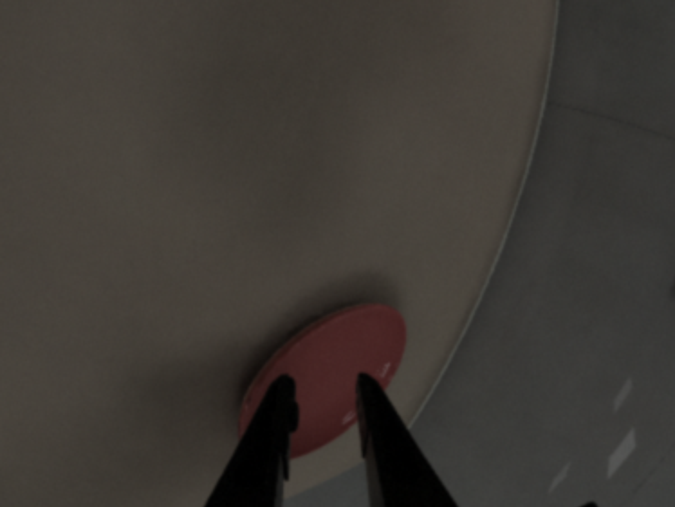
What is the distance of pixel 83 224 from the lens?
112 millimetres

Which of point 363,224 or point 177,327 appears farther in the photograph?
point 363,224

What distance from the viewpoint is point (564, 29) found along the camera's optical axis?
1.140ft

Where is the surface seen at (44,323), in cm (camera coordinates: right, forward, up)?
(-14.1, 11.1, -3.7)

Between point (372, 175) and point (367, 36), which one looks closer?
point (367, 36)

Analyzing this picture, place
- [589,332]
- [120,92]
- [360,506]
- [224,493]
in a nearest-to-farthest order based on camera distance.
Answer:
[224,493]
[120,92]
[589,332]
[360,506]

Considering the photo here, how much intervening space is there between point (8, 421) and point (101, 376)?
79 mm

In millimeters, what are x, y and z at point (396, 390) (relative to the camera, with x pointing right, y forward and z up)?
(80, 406, -182)

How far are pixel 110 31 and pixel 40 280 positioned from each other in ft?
0.373

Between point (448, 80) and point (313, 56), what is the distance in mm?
135

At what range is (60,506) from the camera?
14.1 centimetres

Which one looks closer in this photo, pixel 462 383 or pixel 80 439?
pixel 80 439

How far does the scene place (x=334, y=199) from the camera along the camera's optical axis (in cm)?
20.2

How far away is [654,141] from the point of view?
0.901ft

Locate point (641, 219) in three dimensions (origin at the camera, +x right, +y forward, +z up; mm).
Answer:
(401, 298, 37)

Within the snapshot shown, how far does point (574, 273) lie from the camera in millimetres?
369

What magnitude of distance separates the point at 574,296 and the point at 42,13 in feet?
1.822

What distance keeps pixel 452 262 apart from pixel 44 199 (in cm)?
35.8

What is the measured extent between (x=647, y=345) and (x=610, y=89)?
35.2 centimetres

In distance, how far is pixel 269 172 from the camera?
16.5cm

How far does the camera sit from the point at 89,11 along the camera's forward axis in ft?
0.249

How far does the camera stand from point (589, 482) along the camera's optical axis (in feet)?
0.977

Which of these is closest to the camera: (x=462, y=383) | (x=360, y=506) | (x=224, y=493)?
(x=224, y=493)
